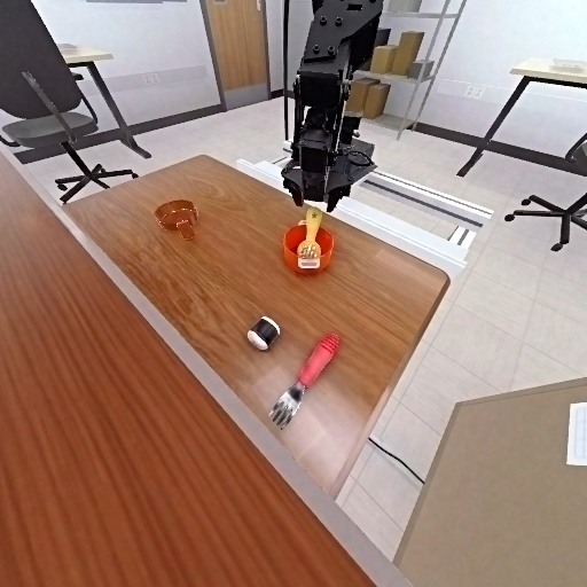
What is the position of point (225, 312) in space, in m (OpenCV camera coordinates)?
(-0.105, 0.029, 0.311)

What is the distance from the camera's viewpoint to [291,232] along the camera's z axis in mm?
367

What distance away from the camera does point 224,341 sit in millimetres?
285

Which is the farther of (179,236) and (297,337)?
(179,236)

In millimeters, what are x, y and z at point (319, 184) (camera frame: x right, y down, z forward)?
(30, -129, 240)

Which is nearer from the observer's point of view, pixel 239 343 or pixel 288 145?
pixel 239 343

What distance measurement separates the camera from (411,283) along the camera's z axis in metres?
0.348

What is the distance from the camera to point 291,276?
0.353 m

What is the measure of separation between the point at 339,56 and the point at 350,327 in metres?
0.278

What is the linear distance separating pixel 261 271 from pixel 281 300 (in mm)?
73

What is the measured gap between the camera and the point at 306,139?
0.197 m

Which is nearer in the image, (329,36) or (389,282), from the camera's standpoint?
(329,36)

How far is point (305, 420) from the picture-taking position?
0.762ft

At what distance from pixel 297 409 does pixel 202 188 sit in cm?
54.4

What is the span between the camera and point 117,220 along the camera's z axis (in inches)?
17.20

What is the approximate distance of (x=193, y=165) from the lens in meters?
0.587

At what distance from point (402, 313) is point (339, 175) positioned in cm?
22.2
